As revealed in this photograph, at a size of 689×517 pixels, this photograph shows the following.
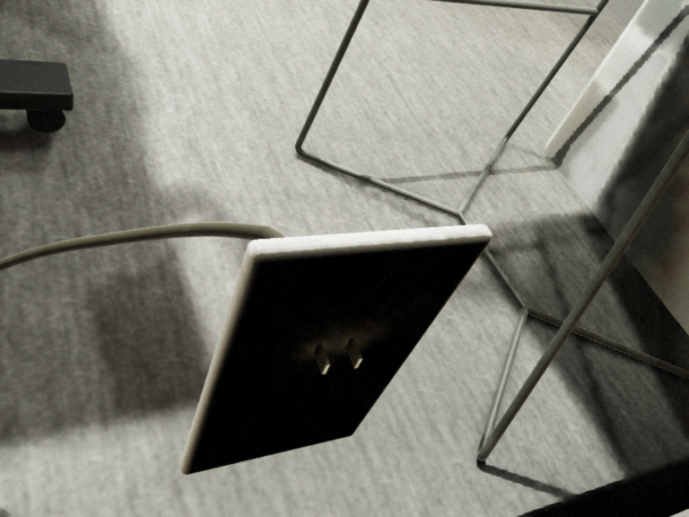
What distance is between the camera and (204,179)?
3.014ft

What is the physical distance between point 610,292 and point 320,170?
20.26 inches

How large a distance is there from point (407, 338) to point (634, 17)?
42.13 inches

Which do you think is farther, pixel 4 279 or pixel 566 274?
pixel 566 274

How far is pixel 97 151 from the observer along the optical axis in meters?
0.89

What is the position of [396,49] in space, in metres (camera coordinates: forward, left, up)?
(1.362, -0.110, 0.446)

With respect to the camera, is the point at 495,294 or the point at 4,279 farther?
the point at 495,294

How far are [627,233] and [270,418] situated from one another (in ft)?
1.35

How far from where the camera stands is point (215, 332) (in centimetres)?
75.5

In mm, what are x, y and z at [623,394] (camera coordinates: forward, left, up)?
(902, -396, -192)

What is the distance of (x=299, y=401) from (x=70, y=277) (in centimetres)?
57.5

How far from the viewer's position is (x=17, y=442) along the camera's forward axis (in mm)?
605

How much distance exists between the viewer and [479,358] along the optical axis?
0.86 m

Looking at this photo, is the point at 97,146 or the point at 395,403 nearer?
the point at 395,403

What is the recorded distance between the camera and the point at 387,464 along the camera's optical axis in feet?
2.34

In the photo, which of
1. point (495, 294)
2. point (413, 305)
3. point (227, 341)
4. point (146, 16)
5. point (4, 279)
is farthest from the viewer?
point (146, 16)

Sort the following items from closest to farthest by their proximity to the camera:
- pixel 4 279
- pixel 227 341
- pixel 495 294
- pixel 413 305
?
pixel 227 341 < pixel 413 305 < pixel 4 279 < pixel 495 294

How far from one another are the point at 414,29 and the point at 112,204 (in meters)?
0.90

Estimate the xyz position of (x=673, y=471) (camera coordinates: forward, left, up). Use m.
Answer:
(0.837, -0.432, -0.280)

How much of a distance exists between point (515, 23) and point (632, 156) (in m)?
0.71

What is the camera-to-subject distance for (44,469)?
1.956ft

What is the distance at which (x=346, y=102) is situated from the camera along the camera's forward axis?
116.7 centimetres

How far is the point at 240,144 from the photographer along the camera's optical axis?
3.261 feet
